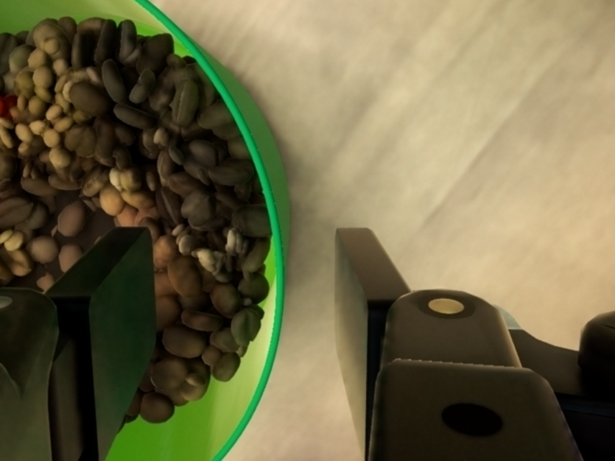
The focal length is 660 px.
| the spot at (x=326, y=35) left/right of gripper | right |
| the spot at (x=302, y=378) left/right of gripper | right |
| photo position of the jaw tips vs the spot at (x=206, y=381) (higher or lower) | higher |
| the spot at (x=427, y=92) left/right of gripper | right |
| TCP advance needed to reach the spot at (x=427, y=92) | 4 cm |
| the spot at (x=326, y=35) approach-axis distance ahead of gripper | 5 cm |
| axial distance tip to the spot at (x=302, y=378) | 5 cm |
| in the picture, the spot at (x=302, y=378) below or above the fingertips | below |
